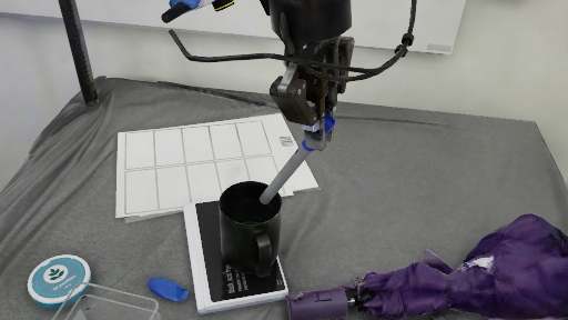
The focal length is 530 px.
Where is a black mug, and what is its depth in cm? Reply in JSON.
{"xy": [240, 243], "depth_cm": 67.4}
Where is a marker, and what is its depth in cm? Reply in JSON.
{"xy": [291, 168], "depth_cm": 59.9}
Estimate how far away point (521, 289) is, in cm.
67.3
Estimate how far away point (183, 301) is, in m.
0.704
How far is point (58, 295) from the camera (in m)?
0.680
